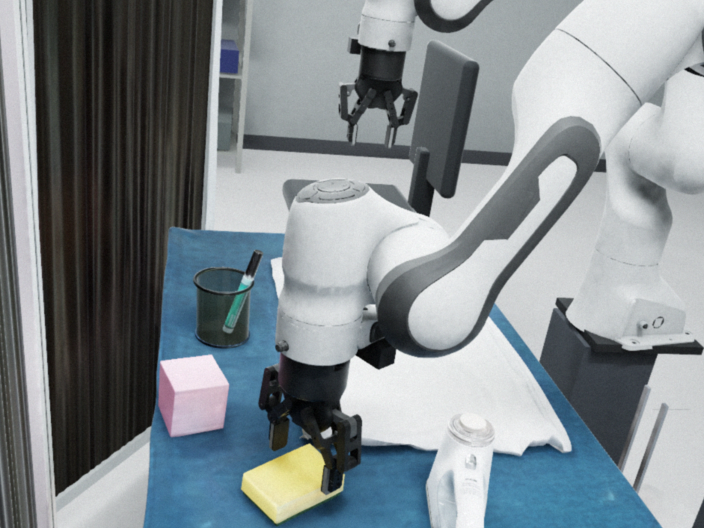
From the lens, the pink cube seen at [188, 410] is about thirty-seven inches away.
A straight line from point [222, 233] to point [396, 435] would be twenty-eight inches long.
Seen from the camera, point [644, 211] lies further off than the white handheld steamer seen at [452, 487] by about sixteen inches.
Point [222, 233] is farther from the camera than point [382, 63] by twelve inches.
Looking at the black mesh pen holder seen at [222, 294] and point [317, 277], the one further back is the black mesh pen holder seen at [222, 294].
